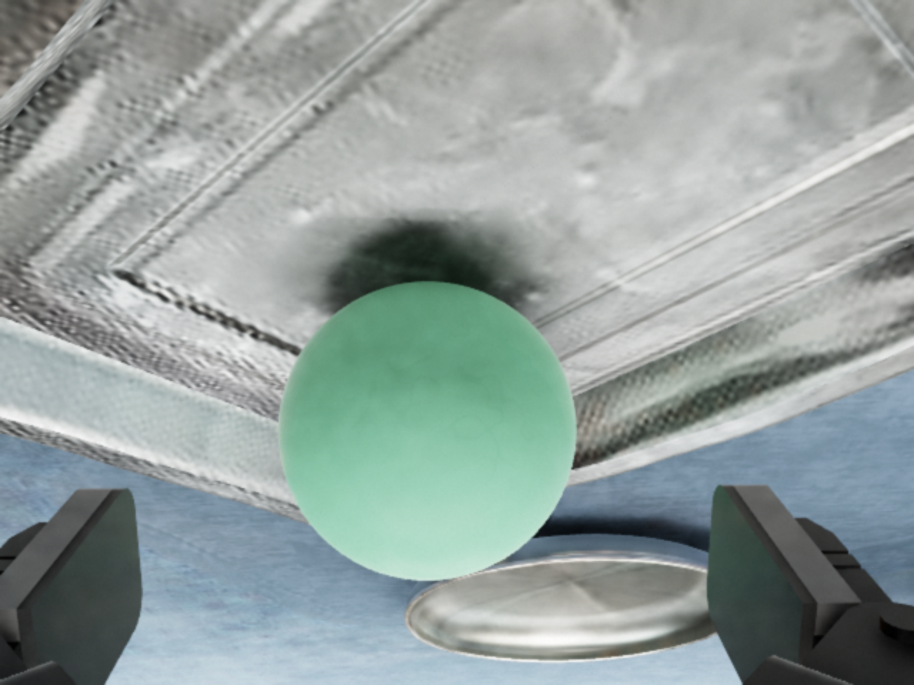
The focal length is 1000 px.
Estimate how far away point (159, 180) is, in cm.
19.1
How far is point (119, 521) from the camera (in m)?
0.140
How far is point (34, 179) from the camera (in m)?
0.191
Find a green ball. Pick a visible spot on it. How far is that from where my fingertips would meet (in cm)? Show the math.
Where the fingertips would meet: pixel (426, 528), depth ≈ 15.5 cm
Green ball: pixel (463, 455), depth ≈ 18.5 cm
Ahead = object depth - fingertip depth = 18.5 - 15.5 = 3.0 cm
Right of the fingertips ≈ 0.6 cm
Down from the fingertips ≈ -0.8 cm
Distance = sqrt(ahead^2 + right^2 + down^2) = sqrt(3.0^2 + 0.6^2 + (-0.8)^2) = 3.2 cm
